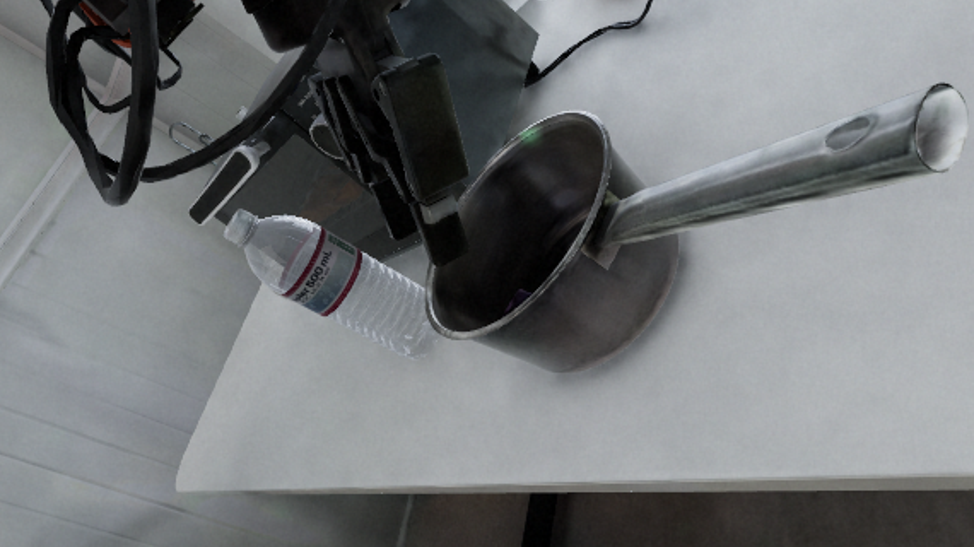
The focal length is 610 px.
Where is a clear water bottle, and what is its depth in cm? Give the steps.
Pixel: (322, 274)
Edges: (249, 231), (438, 339)
Span in pixels = sqrt((438 - 249)**2 + (339 - 231)**2) = 218 px
Physical span ~ 17.7 cm
Distance from the camera = focal length * physical span / span in pixels = 610 * 17.7 / 218 = 49.5 cm
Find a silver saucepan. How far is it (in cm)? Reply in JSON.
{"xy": [580, 204], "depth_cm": 43.0}
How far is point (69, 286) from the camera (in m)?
1.390
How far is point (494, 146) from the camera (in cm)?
55.2
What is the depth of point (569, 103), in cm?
54.7
